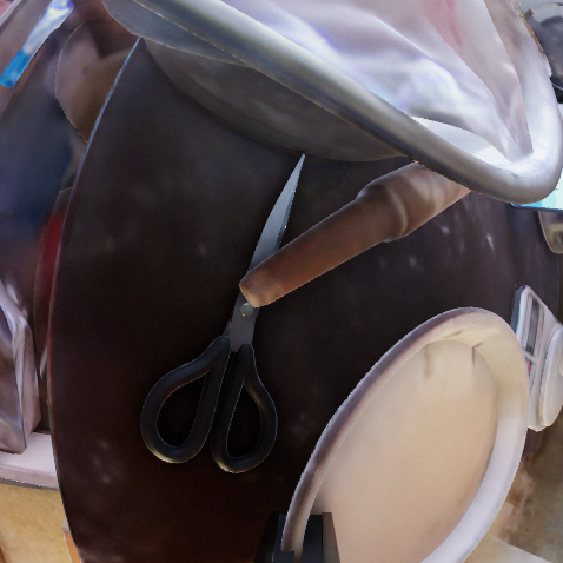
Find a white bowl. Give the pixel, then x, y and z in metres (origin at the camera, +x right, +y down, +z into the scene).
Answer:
[412, 503], at (0.073, 0.127, 0.137)

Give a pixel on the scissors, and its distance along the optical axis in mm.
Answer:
(243, 318), 157 mm

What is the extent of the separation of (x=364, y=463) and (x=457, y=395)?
73mm

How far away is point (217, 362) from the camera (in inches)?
5.81

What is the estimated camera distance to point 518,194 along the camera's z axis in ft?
0.326

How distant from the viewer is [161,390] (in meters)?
0.136

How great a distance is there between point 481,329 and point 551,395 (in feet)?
0.959

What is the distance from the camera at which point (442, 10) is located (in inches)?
4.89

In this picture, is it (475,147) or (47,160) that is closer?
(475,147)

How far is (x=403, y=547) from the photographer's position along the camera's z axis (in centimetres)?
13.4

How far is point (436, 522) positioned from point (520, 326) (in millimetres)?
221

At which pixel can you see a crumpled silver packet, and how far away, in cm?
(6, 421), 15.3 cm

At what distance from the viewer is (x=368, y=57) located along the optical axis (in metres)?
0.072

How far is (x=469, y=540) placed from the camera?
0.145 m

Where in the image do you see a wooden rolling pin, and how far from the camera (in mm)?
(293, 264), 143 mm

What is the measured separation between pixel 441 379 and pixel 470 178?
0.110 meters

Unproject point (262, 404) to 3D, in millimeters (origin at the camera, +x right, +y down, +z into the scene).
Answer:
(-11, 64, 155)

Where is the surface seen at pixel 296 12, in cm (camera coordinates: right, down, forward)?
(0.1, -8.9, 7.7)

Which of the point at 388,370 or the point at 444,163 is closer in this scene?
the point at 444,163

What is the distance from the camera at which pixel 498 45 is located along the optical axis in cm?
14.4

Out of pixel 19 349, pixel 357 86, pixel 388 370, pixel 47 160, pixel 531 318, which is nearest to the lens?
pixel 357 86
